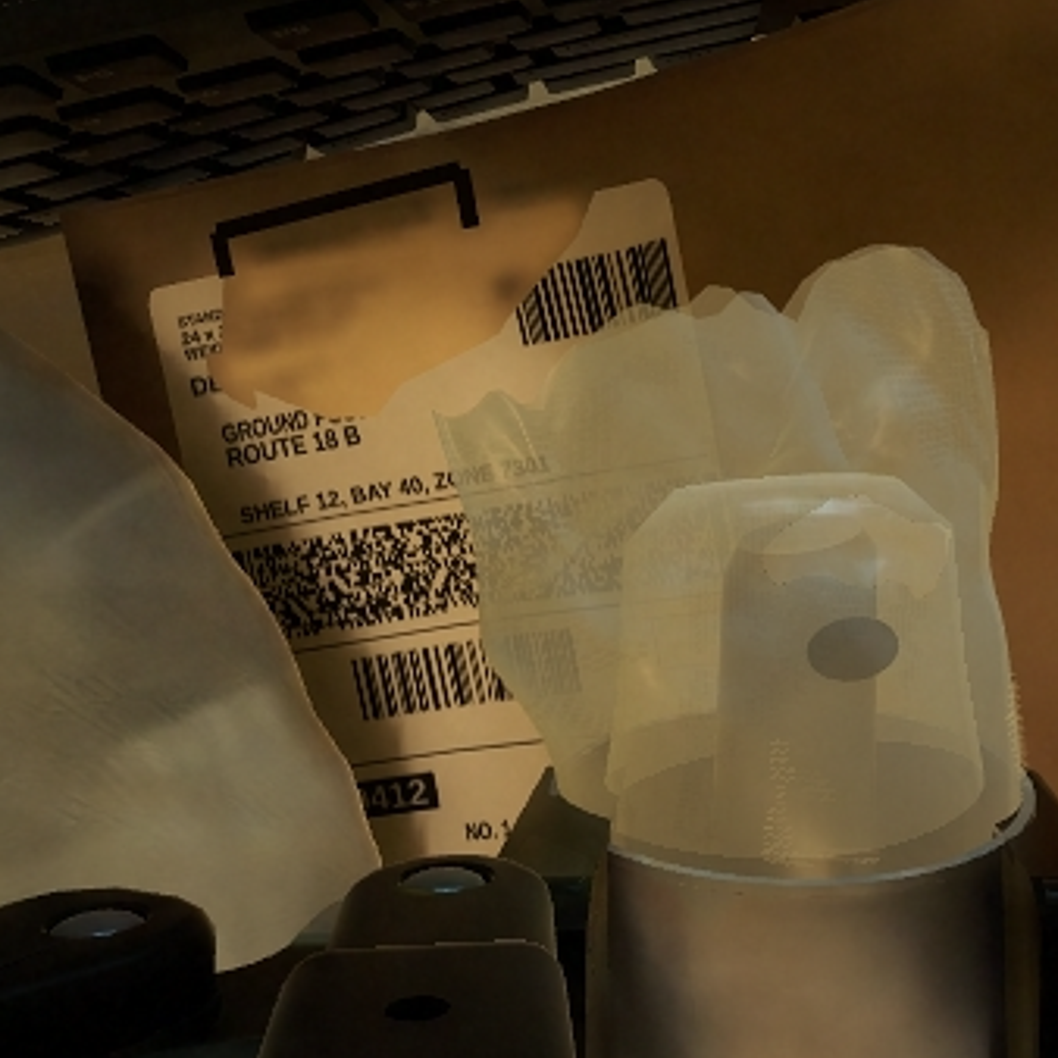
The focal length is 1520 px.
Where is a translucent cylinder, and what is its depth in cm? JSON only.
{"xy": [827, 912], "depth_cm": 10.1}
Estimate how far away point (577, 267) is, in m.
0.255
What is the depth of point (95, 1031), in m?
0.075
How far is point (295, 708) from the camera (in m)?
0.240
